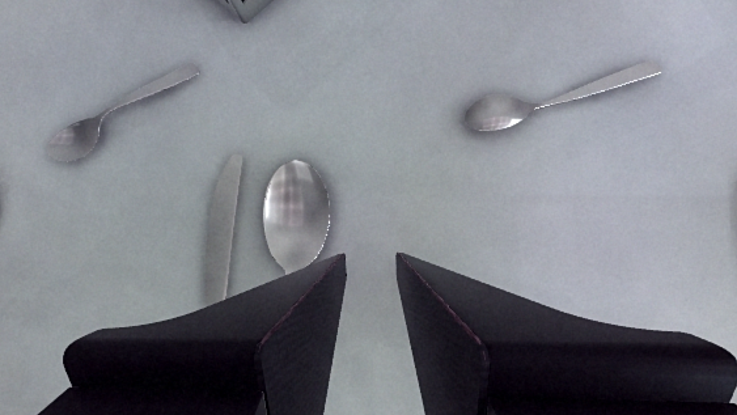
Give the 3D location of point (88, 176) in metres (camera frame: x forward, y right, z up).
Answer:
(0.192, -0.212, 0.024)

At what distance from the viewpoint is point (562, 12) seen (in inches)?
8.35

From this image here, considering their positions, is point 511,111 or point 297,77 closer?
point 511,111

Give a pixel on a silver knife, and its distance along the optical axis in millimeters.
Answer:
(221, 258), 177 millimeters

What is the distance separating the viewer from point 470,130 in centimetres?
19.7

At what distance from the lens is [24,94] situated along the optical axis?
0.669 ft

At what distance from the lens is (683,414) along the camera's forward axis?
36 mm

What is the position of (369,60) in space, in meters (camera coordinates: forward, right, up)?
(0.207, -0.001, 0.108)

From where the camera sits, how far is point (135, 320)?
0.571 feet

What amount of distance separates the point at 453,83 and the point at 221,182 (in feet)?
0.585

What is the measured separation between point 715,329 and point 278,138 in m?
0.292

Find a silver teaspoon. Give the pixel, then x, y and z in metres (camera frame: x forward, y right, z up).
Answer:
(508, 115), at (0.182, 0.086, 0.057)

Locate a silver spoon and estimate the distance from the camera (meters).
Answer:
[283, 219], 0.182 meters

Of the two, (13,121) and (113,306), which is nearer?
(113,306)

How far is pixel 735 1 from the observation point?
0.212m

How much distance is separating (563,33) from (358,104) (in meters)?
0.153

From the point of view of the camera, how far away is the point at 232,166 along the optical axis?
0.189 metres

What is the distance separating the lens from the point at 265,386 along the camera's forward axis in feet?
0.124

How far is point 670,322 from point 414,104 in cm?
20.3

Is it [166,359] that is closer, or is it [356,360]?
[166,359]
